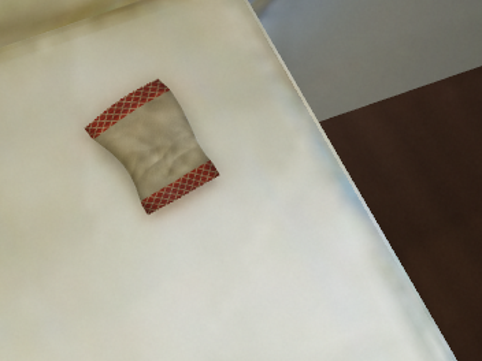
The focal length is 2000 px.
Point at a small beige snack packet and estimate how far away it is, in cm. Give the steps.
Position in the image: (167, 159)
Edge pixels: (124, 167), (190, 124)
Size in pixels = sqrt((190 - 124)**2 + (167 - 124)**2) = 79 px
Real size ~ 5.0 cm
Distance = focal length * real size / size in pixels = 2000 * 5.0 / 79 = 126.6 cm
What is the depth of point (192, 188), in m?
1.243
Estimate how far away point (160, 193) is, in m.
1.238
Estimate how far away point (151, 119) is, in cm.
125.4
